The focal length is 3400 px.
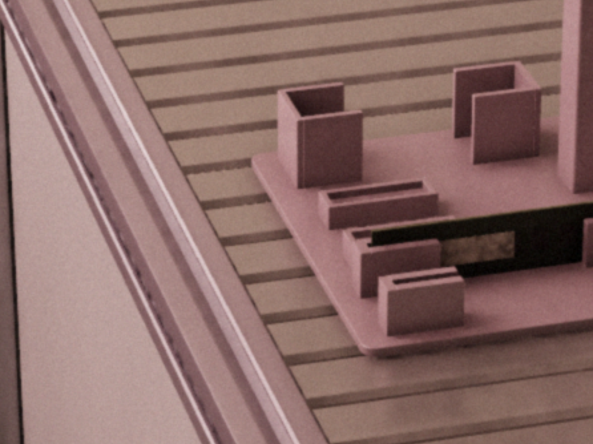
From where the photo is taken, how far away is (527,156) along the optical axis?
1721 millimetres

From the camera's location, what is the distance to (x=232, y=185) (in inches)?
67.24

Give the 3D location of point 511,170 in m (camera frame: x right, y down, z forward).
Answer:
(0.108, -0.026, 1.709)

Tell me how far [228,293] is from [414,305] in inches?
3.98

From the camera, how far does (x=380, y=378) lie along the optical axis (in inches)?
60.50

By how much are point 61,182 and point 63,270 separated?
0.061 meters

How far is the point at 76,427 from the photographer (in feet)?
6.577

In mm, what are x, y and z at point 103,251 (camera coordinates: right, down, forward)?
(-105, 16, 1845)

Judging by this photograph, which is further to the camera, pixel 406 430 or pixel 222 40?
pixel 222 40

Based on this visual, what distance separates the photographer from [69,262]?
76.96 inches

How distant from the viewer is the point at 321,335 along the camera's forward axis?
157.2 centimetres

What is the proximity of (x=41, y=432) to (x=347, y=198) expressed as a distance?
529 mm

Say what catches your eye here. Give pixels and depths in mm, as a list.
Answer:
- ram module (497, 243): 1604 mm

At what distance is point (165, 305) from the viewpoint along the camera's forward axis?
1.602m

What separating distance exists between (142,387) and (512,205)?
0.234 meters

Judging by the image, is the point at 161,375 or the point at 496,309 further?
the point at 161,375

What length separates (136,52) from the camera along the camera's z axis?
1850mm
